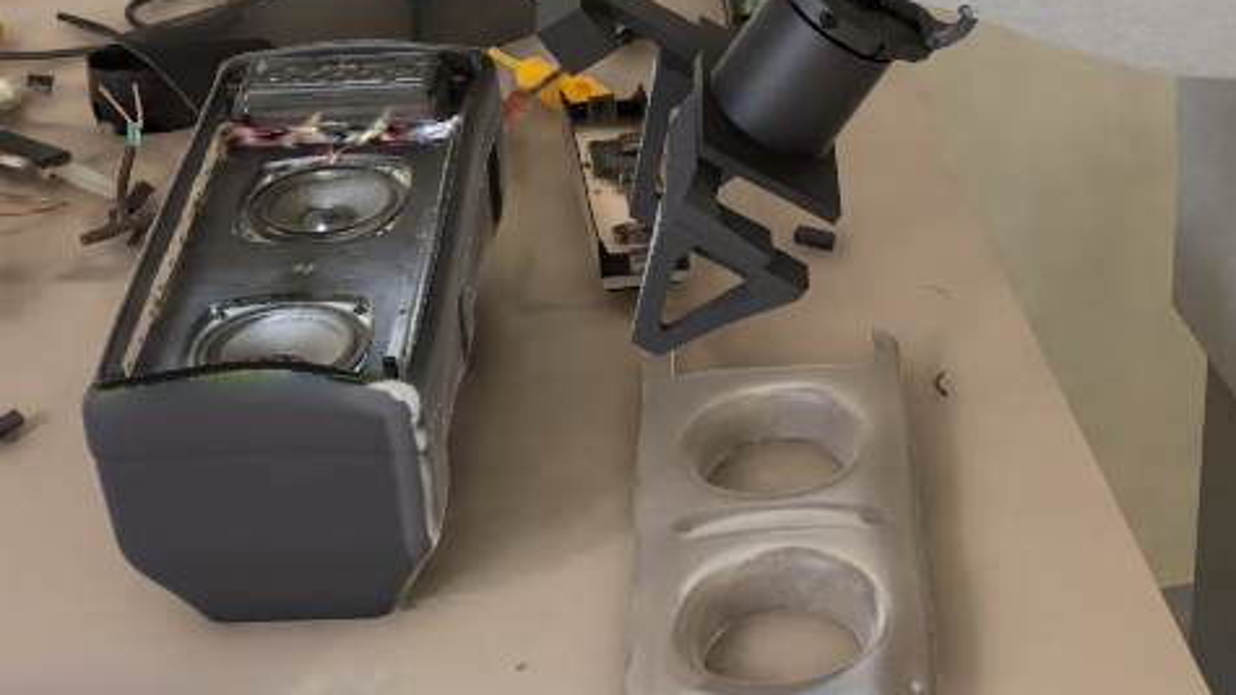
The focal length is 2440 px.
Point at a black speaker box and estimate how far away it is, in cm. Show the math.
Location: (300, 245)
Opposite edges: (125, 292), (468, 358)
Apparent span = √((468 − 125)² + (358 − 292)²) = 349 px
Actual span ≈ 15.6 cm
Distance from the camera = focal length × actual span ÷ apparent span = 2440 × 15.6 ÷ 349 = 109.1 cm
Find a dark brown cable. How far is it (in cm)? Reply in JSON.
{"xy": [123, 191], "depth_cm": 134.5}
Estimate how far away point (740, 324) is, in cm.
123.7
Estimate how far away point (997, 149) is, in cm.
191.2
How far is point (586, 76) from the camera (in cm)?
147.1
